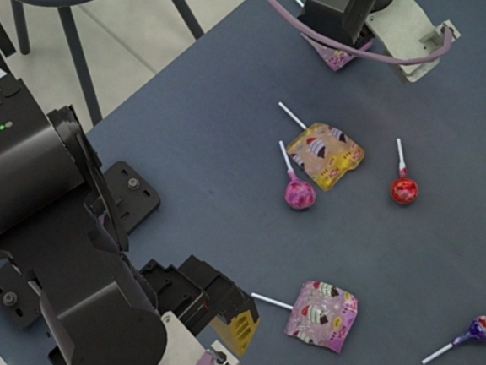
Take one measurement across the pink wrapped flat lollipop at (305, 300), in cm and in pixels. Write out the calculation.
Real span ≈ 6.0 cm
Endpoints: (291, 335), (314, 281)
Span in the image = √((314 - 291)² + (335 - 281)²) = 59 px
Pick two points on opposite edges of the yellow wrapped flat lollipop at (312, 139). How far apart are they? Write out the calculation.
Real span ≈ 5.4 cm
Endpoints: (293, 158), (327, 125)
Span in the image = √((327 - 293)² + (158 - 125)²) = 47 px
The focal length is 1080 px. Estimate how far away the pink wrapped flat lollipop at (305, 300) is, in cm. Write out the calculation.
Depth = focal length × real span / span in the image = 1080 × 6.0 / 59 = 109.8 cm
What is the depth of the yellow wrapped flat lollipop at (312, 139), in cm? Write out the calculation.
Depth = focal length × real span / span in the image = 1080 × 5.4 / 47 = 124.1 cm
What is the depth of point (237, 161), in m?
1.186
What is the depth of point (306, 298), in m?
1.097
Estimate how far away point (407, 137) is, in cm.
117.5
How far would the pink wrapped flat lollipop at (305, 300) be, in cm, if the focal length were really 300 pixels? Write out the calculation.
Depth = focal length × real span / span in the image = 300 × 6.0 / 59 = 30.5 cm
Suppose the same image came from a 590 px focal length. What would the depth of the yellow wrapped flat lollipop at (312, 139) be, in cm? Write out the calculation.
Depth = focal length × real span / span in the image = 590 × 5.4 / 47 = 67.8 cm
